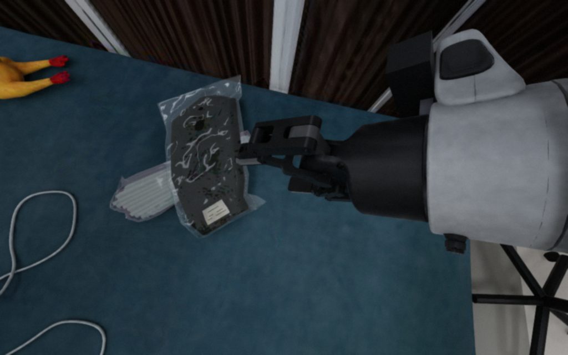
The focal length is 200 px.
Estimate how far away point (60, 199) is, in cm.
33.7
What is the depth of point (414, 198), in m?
0.118
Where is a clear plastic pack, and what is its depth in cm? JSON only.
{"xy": [153, 189], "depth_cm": 33.0}
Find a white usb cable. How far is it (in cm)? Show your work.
Location: (13, 219)
Edges: (9, 238), (62, 249)
Size in pixels = √((62 - 9)² + (249 - 238)²) = 54 px
Actual size ≈ 8.2 cm
Distance from the camera = focal length × actual size / size in pixels = 200 × 8.2 / 54 = 30.4 cm
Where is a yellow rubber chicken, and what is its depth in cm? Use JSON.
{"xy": [13, 69], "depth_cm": 35.5}
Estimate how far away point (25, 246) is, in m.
0.315
